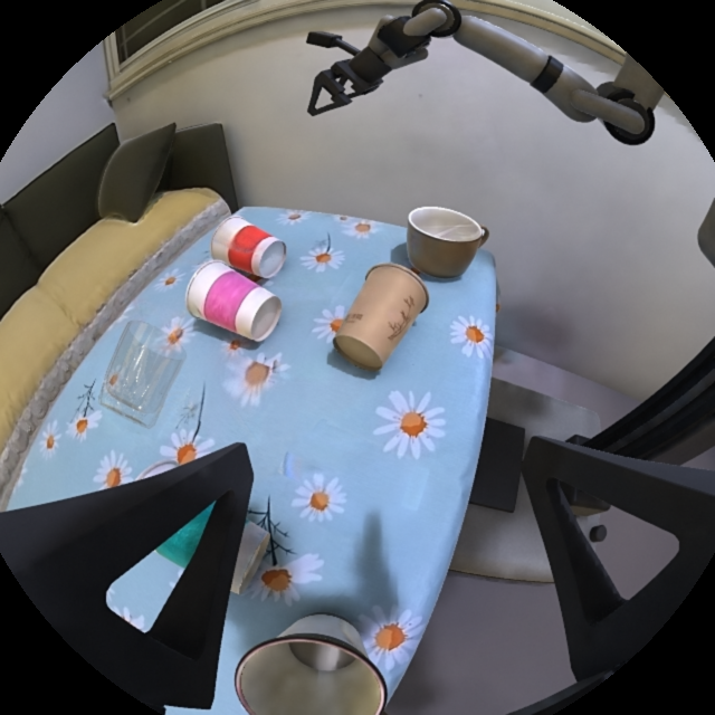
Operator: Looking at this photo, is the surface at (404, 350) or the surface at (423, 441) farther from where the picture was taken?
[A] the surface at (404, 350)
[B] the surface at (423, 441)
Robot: [A] the surface at (404, 350)
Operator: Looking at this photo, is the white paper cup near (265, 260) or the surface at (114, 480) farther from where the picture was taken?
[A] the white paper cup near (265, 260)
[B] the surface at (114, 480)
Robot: [A] the white paper cup near (265, 260)
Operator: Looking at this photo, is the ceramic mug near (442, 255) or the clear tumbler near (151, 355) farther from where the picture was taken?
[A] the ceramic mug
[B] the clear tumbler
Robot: [A] the ceramic mug
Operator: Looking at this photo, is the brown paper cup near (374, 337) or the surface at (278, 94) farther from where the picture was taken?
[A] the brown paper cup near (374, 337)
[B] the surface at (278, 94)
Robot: [B] the surface at (278, 94)
